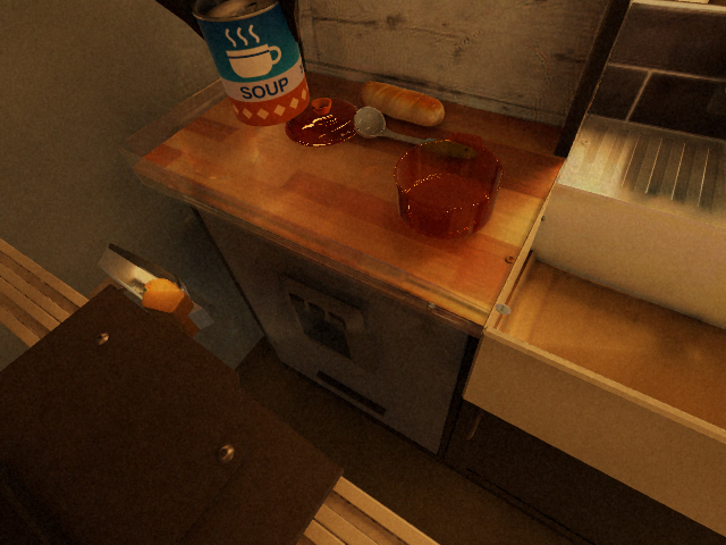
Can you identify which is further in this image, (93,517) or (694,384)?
(694,384)

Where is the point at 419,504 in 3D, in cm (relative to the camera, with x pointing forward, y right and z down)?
(66.5, 9.7, 39.9)

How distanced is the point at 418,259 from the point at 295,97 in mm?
160

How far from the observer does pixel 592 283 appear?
0.394 meters

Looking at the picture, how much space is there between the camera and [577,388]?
24.7 centimetres

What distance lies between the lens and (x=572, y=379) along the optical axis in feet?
0.799

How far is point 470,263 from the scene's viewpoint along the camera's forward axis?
0.294 m

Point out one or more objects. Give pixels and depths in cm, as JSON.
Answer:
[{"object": "soup can", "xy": [256, 26], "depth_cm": 25.5}, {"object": "transparent amber bowl", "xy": [457, 178], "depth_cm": 35.0}, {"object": "grey spoon", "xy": [373, 127], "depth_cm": 40.7}]

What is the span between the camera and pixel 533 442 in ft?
1.317

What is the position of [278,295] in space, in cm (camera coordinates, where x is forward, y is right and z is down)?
(50.2, -11.0, 3.0)

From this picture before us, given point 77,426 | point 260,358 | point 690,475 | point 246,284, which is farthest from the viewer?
point 260,358

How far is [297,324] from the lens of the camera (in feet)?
1.794

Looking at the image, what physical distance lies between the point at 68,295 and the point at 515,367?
0.999 ft

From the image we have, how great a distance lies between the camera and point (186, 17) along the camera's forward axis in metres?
0.266

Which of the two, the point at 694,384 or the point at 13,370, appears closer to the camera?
the point at 13,370

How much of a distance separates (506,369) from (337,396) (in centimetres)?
53.9

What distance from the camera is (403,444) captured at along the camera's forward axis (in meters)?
0.725

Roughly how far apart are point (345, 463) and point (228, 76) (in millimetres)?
661
